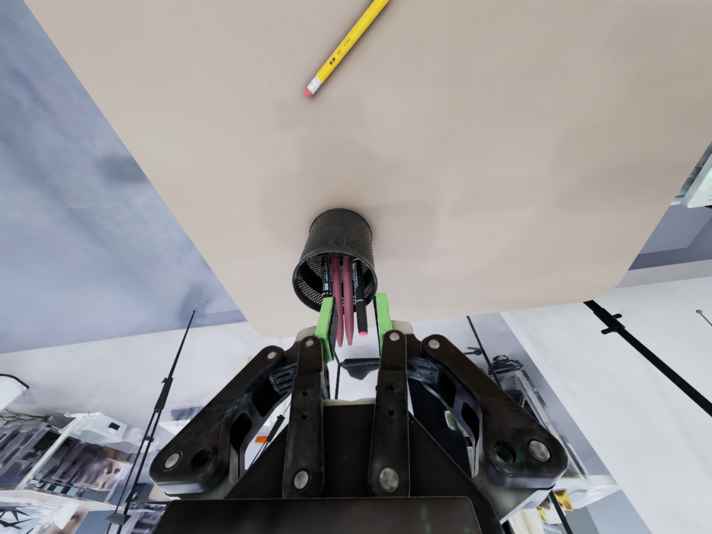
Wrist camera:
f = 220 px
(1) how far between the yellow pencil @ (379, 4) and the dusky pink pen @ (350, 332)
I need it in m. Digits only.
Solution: 0.270
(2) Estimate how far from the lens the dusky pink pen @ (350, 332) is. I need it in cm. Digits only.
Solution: 21.7
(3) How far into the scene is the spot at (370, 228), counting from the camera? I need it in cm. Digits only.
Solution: 28.4
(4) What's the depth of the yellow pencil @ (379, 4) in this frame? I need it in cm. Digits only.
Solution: 17.0
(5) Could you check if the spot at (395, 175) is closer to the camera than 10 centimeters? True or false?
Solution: false
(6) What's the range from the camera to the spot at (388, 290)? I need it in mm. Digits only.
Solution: 349
